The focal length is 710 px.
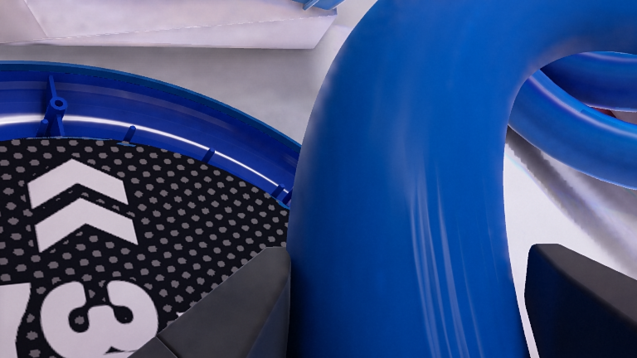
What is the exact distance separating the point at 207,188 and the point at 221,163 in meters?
0.033

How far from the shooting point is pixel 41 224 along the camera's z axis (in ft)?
0.761

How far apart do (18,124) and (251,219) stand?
0.094 metres

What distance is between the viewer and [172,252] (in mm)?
250

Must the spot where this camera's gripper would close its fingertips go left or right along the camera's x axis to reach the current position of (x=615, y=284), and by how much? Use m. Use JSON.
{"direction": "right", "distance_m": 0.024}

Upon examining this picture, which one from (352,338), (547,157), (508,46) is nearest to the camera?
(352,338)

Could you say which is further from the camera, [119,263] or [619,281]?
[119,263]

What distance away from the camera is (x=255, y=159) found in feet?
1.025

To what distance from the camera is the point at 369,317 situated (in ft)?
0.287

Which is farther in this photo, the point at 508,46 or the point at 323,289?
the point at 508,46

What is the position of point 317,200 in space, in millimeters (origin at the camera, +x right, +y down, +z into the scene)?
(0, 3, 103)

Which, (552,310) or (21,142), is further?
(21,142)

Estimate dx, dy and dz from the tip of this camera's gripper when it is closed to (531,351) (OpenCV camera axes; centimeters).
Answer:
(8.9, 6.7, 22.9)

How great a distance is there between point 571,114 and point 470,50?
30.3cm

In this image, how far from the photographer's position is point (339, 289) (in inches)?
3.59

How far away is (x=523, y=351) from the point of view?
93 mm

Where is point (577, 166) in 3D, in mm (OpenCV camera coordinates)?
(150, -7, 411)

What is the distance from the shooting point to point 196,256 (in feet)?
0.834

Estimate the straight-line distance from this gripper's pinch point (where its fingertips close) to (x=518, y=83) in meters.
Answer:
0.056

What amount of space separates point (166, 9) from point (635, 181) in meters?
0.270

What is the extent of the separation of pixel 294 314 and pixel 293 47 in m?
0.290

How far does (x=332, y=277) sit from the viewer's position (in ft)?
0.304

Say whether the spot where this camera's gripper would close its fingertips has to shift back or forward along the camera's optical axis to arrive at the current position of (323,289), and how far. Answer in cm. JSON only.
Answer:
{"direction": "back", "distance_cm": 1.7}

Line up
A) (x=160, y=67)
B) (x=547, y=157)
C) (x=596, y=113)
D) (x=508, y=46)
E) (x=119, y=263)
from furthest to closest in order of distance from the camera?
1. (x=547, y=157)
2. (x=596, y=113)
3. (x=160, y=67)
4. (x=119, y=263)
5. (x=508, y=46)

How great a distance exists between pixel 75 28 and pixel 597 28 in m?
0.192

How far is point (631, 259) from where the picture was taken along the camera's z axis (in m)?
0.424

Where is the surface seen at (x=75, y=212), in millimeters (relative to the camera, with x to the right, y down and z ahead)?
(-82, 11, 240)
